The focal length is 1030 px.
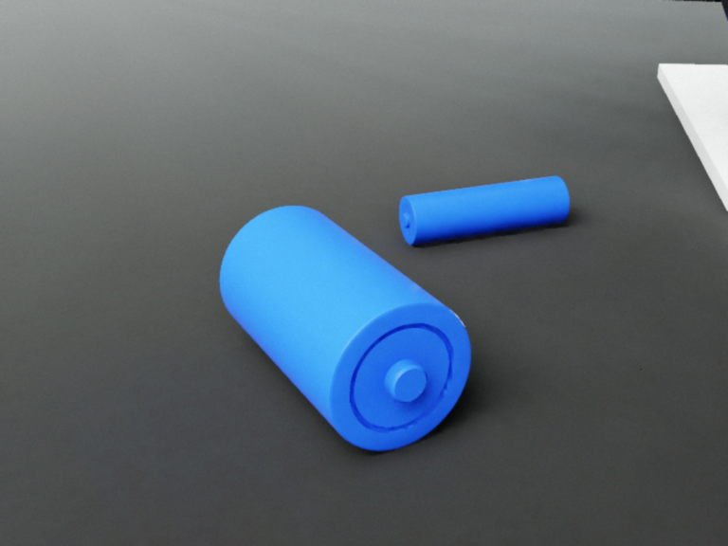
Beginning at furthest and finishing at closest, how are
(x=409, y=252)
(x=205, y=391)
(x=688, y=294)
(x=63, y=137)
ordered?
(x=63, y=137) → (x=409, y=252) → (x=688, y=294) → (x=205, y=391)

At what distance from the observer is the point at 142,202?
0.335 m

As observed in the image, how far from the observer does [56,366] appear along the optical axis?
242 mm

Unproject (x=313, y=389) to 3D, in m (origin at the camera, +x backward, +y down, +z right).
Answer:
(-0.203, 0.023, -0.010)

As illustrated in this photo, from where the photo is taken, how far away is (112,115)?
1.382 feet

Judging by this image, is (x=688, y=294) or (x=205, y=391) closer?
(x=205, y=391)

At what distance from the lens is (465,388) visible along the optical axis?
0.232 metres

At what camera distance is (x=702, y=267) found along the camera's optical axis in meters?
0.286

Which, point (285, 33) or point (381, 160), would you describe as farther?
point (285, 33)

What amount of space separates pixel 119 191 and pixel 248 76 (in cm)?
14.7

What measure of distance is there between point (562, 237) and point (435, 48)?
23.6 cm

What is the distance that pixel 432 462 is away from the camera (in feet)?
0.678

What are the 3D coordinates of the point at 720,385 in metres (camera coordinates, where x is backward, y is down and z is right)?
(-0.231, 0.025, 0.080)

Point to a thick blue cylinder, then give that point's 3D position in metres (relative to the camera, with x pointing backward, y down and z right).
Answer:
(312, 267), at (-0.215, -0.001, -0.011)

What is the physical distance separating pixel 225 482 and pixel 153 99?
0.899ft

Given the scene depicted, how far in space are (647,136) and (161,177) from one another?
182 mm

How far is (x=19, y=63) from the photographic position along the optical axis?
49.8cm

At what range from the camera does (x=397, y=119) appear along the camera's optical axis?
411 mm

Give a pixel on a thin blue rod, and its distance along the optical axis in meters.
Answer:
[424, 210], 0.295 meters
